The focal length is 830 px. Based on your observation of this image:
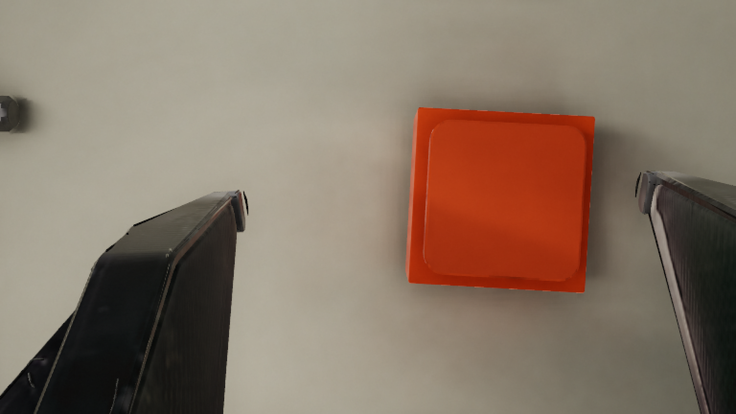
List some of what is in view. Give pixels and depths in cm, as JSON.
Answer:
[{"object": "orange square block", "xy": [535, 209], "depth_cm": 14.1}]

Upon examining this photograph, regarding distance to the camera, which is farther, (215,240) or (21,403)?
(215,240)

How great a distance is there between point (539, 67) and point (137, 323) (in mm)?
117

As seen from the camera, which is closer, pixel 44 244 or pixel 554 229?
pixel 554 229

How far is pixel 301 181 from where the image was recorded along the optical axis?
16.7 centimetres

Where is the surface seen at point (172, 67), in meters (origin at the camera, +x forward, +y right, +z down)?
(0.167, -0.040, -0.028)

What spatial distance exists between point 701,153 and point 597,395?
0.05m

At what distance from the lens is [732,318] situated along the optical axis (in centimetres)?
8.4

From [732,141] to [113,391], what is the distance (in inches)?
5.52

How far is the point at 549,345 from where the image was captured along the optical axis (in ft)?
0.55

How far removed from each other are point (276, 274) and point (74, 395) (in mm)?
104

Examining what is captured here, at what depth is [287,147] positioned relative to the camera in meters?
0.17

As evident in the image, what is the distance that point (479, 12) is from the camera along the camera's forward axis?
0.17 m

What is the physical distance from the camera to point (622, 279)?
0.17 meters

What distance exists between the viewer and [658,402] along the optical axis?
6.56 inches

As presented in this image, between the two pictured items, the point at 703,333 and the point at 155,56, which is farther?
the point at 155,56

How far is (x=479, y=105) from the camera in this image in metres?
0.17

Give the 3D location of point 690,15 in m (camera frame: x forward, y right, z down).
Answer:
(0.165, 0.064, -0.038)
